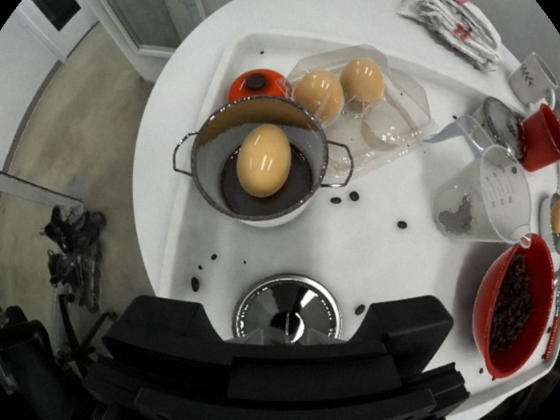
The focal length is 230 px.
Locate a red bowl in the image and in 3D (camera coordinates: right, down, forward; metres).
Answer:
(484, 317), at (0.193, 0.102, 0.136)

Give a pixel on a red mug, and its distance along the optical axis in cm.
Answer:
[531,161], 18.0 cm

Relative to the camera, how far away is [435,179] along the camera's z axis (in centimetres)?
20.6

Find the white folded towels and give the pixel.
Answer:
[473,51]

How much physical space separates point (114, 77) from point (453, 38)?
1.930 m

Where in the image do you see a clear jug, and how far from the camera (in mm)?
(460, 203), 147 mm

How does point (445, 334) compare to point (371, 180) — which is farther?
point (371, 180)

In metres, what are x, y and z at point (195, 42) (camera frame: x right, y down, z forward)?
(-0.128, -0.252, 0.261)

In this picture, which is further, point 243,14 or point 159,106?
point 243,14

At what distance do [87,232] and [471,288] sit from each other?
1429mm

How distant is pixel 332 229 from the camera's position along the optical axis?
0.201 metres

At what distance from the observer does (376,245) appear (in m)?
0.197

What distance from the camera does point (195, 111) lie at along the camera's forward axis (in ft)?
0.773

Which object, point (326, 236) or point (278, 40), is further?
point (278, 40)

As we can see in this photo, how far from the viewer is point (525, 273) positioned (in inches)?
6.32

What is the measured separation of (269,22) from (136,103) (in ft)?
4.114

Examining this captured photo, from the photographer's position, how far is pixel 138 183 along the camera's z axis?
222 millimetres

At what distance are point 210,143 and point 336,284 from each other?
0.531 ft

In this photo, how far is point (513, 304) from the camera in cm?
14.7

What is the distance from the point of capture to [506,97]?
0.768 ft

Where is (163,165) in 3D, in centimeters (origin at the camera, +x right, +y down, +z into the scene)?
(-12.9, -4.9, 22.5)
